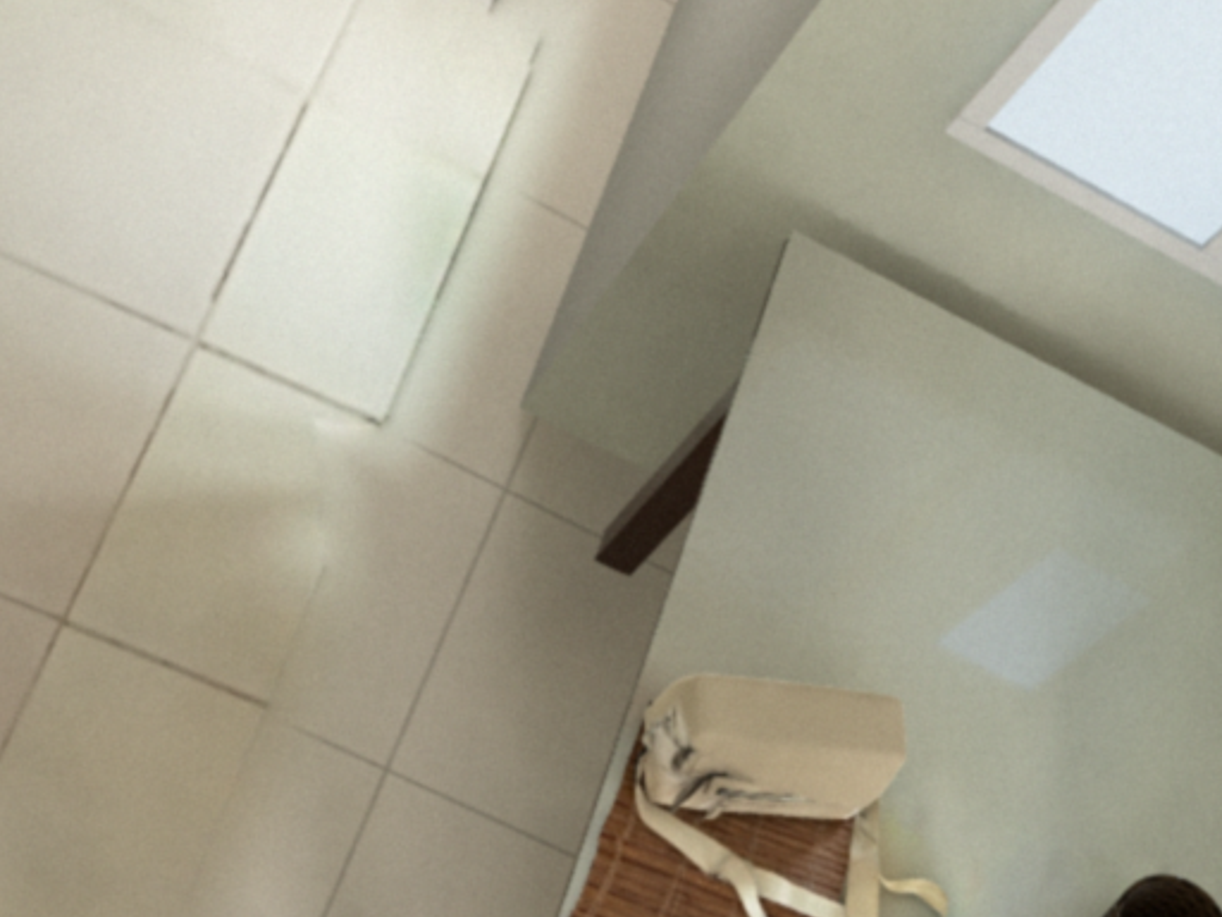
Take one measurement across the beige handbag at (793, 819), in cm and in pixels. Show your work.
Actual size: about 29.9 cm
Edges: (725, 884), (904, 715)
Apparent size = sqrt((904 - 725)^2 + (884 - 715)^2) = 246 px
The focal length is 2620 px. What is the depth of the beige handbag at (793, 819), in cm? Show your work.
Distance = focal length * actual size / apparent size = 2620 * 29.9 / 246 = 318.4 cm
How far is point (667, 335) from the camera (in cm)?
400.7
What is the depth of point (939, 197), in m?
3.580
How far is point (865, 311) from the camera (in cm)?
361.0
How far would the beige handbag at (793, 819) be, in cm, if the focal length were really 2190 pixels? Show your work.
Distance = focal length * actual size / apparent size = 2190 * 29.9 / 246 = 266.2 cm
